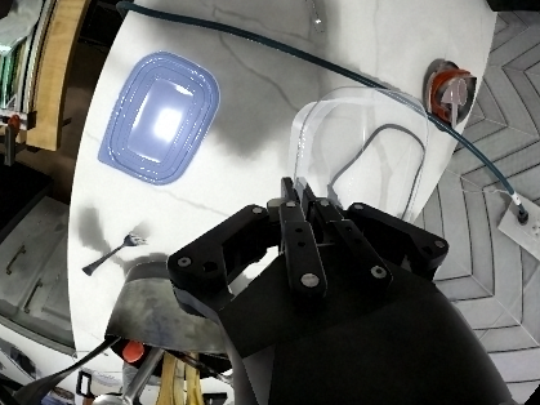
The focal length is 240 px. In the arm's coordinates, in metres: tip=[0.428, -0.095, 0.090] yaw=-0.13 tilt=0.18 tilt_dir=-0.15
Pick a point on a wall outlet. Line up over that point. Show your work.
Wall outlet: at (507, 222)
Spot straight below the gripper: (250, 138)
Error right in the picture ≈ 0.424 m
Error up in the picture ≈ -0.092 m
Picture right, in the arm's axes = (cos(yaw), sin(yaw)) = (cos(-0.13), sin(-0.13)) = (0.992, -0.130)
Picture up, in the arm's axes = (-sin(yaw), cos(yaw)) = (0.130, 0.992)
Move = error right × picture right + error up × picture up = 0.424 × (0.992, -0.130) + (-0.092) × (0.130, 0.992) = (0.409, -0.146) m
Target = tip + move = (0.428, -0.095) + (0.409, -0.146) = (0.837, -0.241) m
Length of the move = √(0.409² + (-0.146)²) = 0.434 m
Lined up before moving (within 0.02 m)? 0.434 ≥ 0.02, so no
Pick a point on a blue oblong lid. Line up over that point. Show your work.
Blue oblong lid: at (184, 108)
Spot straight below the gripper: (250, 138)
Error right in the picture ≈ -0.080 m
Error up in the picture ≈ 0.043 m
Picture right, in the arm's axes = (cos(yaw), sin(yaw)) = (cos(-0.13), sin(-0.13)) = (0.992, -0.130)
Picture up, in the arm's axes = (-sin(yaw), cos(yaw)) = (0.130, 0.992)
Move = error right × picture right + error up × picture up = -0.080 × (0.992, -0.130) + 0.043 × (0.130, 0.992) = (-0.074, 0.053) m
Target = tip + move = (0.428, -0.095) + (-0.074, 0.053) = (0.354, -0.042) m
Length of the move = √((-0.074)² + 0.053²) = 0.091 m
Lined up before moving (within 0.02 m)? 0.091 ≥ 0.02, so no
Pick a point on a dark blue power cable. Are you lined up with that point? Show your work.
Dark blue power cable: at (154, 13)
Spot straight below the gripper: (250, 138)
Error right in the picture ≈ -0.110 m
Error up in the picture ≈ 0.155 m
Picture right, in the arm's axes = (cos(yaw), sin(yaw)) = (cos(-0.13), sin(-0.13)) = (0.992, -0.130)
Picture up, in the arm's axes = (-sin(yaw), cos(yaw)) = (0.130, 0.992)
Move = error right × picture right + error up × picture up = -0.110 × (0.992, -0.130) + 0.155 × (0.130, 0.992) = (-0.089, 0.168) m
Target = tip + move = (0.428, -0.095) + (-0.089, 0.168) = (0.339, 0.073) m
Length of the move = √((-0.089)² + 0.168²) = 0.190 m
Lined up (within 0.02 m)? 0.190 ≥ 0.02, so no
